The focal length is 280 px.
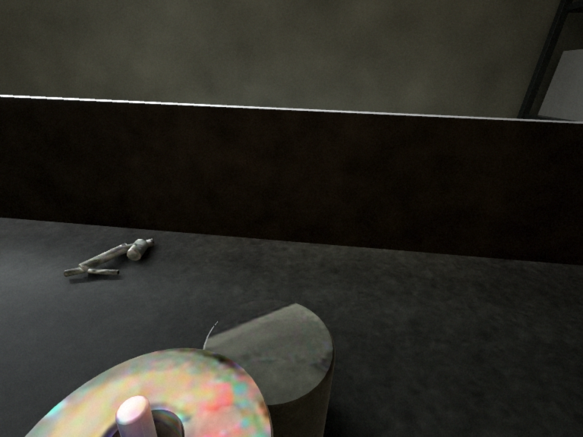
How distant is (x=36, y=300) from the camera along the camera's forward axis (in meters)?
0.341

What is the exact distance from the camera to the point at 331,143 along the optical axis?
0.399m

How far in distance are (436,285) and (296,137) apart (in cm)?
28.7

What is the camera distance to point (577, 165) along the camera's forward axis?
0.379 m

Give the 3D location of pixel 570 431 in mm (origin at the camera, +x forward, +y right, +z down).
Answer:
(230, 229, 175)

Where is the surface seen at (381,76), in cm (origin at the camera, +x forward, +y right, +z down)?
(136.5, 43.9, -69.5)

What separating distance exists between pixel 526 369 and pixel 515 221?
0.229 m

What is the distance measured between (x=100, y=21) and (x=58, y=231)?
57.01 inches

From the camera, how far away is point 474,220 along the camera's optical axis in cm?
42.8

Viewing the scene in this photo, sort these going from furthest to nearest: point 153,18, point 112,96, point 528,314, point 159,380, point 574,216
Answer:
1. point 112,96
2. point 153,18
3. point 574,216
4. point 528,314
5. point 159,380

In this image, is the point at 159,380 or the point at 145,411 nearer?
the point at 145,411

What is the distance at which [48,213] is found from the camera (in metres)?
0.505

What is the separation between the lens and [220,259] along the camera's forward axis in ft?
1.407

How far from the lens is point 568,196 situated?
0.398m

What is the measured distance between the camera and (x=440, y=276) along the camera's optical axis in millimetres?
408

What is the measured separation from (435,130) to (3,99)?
630 mm

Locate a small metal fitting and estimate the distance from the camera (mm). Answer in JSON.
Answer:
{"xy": [137, 246], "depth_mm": 414}

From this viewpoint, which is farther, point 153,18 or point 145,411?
point 153,18
